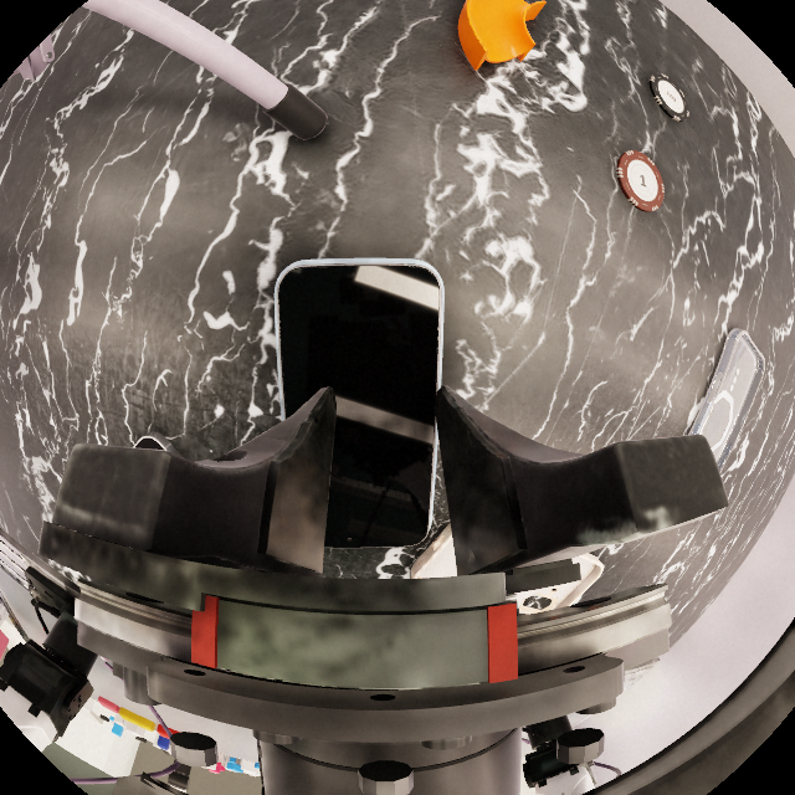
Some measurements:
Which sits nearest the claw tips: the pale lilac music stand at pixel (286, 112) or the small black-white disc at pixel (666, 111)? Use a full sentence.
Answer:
Of the pale lilac music stand at pixel (286, 112) and the small black-white disc at pixel (666, 111), the manipulator's fingertips sit nearer to the pale lilac music stand.
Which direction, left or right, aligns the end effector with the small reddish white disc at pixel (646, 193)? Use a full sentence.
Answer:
Relative to the end effector, the small reddish white disc at pixel (646, 193) falls on the right.
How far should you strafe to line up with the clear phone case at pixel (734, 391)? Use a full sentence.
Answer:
To be in line with the clear phone case at pixel (734, 391), the fingertips should slide 28.7 cm right.
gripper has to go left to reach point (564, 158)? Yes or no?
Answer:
no
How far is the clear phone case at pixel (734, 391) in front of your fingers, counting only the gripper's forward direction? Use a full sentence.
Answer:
Along the tool axis, the clear phone case at pixel (734, 391) sits beyond the tool tip by 1.6 cm.
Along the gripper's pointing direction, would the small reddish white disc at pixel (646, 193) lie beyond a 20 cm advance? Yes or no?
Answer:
no
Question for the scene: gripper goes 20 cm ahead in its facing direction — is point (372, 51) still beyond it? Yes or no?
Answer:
no
